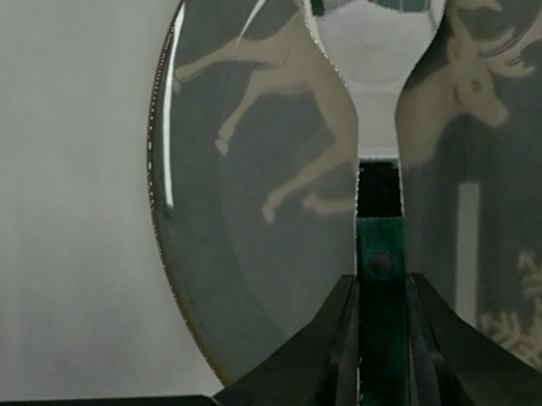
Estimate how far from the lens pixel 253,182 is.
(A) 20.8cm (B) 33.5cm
(A) 20.8cm

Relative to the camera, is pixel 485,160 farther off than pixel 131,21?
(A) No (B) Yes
(A) No

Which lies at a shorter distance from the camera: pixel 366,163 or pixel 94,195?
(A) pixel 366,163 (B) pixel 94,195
(A) pixel 366,163

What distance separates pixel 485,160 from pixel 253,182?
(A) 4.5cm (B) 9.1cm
(B) 9.1cm

